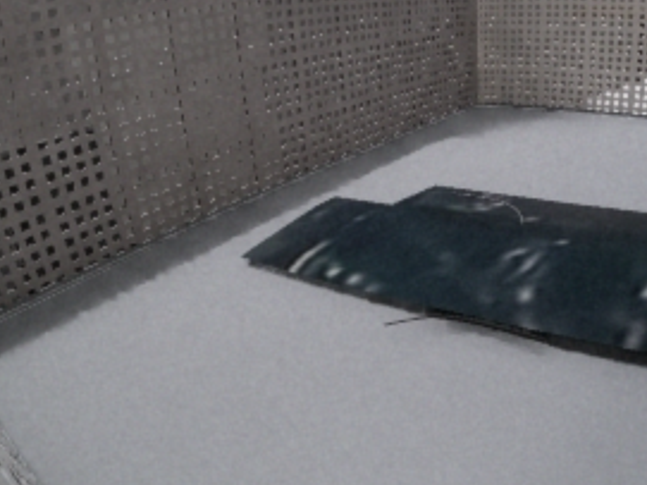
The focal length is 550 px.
<question>Okay, the point at column 490, row 256 versus the point at column 631, row 361: which one's closer to the camera?</question>
<answer>point at column 631, row 361</answer>
<question>Which object lies further away from the lens, the point at column 242, row 230 or the point at column 349, row 354?</question>
<answer>point at column 242, row 230</answer>
<question>Depth reading at the point at column 213, row 369, in cm? Digits only.</question>
<answer>12.4</answer>
<question>Depth estimate for the point at column 1, row 316, please. [cm] Digits only.</question>
<answer>15.4</answer>
<question>What is the depth value of the point at column 206, row 268, in cm? Digits only.</question>
<answer>17.4</answer>
